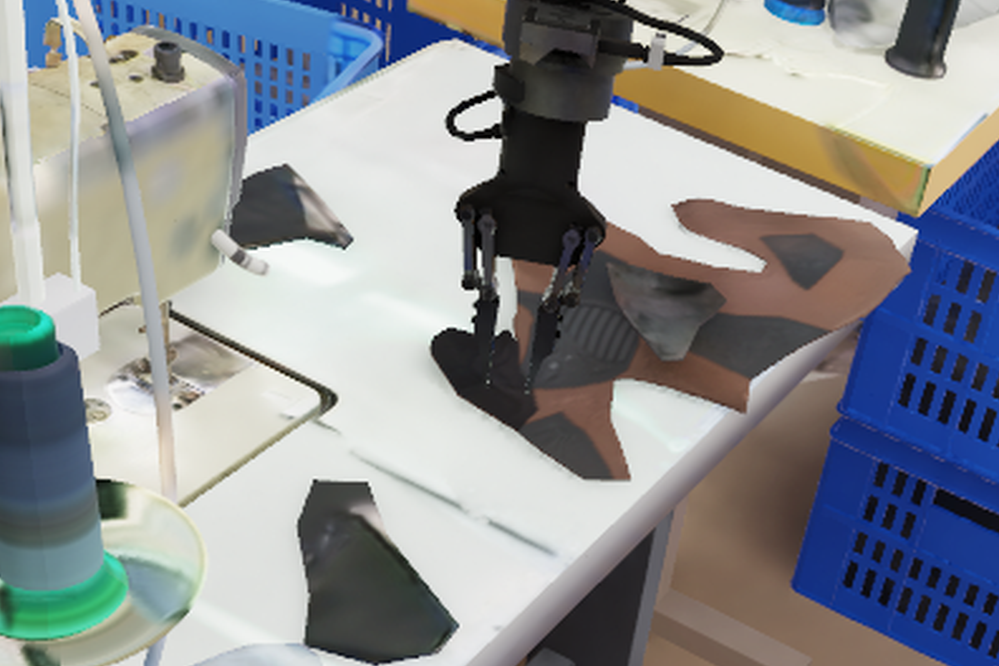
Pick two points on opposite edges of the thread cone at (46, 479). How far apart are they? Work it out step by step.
Physical size ≈ 12.5 cm
Edges: (46, 312), (46, 640)
Size in pixels = 640 - 312 = 328 px
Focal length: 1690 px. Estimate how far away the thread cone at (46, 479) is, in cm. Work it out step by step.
Depth = focal length * physical size / size in pixels = 1690 * 12.5 / 328 = 64.4 cm
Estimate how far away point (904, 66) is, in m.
1.595
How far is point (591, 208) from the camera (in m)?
1.034
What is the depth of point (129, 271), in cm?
97.9
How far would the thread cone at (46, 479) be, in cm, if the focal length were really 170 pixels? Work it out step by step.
Depth = focal length * physical size / size in pixels = 170 * 12.5 / 328 = 6.5 cm
